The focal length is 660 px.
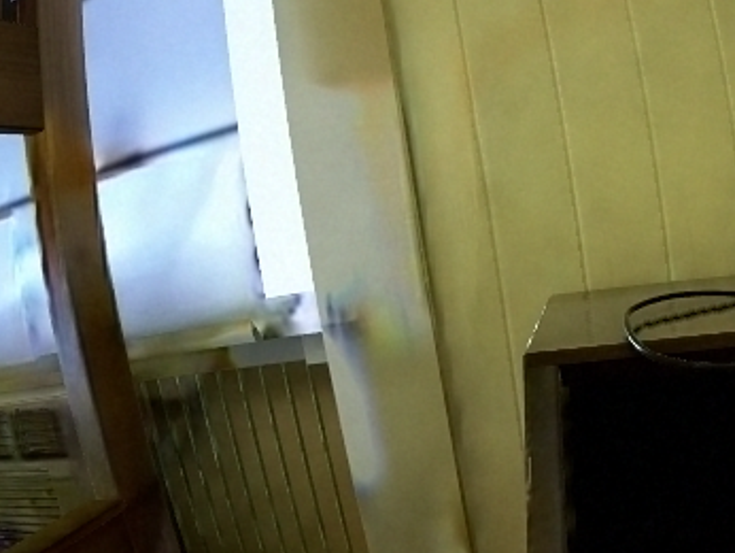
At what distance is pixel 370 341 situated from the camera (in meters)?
0.678

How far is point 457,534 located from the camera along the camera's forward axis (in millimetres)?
669

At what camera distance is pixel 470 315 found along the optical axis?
0.658 meters

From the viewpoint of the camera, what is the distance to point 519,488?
0.658 m

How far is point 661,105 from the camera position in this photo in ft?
1.895

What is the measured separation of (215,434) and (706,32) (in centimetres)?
74.4

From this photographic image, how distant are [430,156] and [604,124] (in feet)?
0.572

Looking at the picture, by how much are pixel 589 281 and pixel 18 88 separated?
62.3 centimetres

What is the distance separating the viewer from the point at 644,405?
57.9 centimetres

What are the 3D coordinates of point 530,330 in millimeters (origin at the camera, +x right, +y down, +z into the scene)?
(161, 53, 640)

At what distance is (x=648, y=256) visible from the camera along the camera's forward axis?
595 mm

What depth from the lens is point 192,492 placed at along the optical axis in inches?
34.06

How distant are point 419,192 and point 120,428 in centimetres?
41.8

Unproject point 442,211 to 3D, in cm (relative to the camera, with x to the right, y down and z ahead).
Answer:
(7.4, -6.5, 65.7)

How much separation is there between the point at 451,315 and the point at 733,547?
354 millimetres

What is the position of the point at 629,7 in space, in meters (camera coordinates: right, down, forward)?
(0.245, -0.271, 0.578)

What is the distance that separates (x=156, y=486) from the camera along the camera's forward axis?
2.416 ft

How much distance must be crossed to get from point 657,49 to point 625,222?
0.573ft
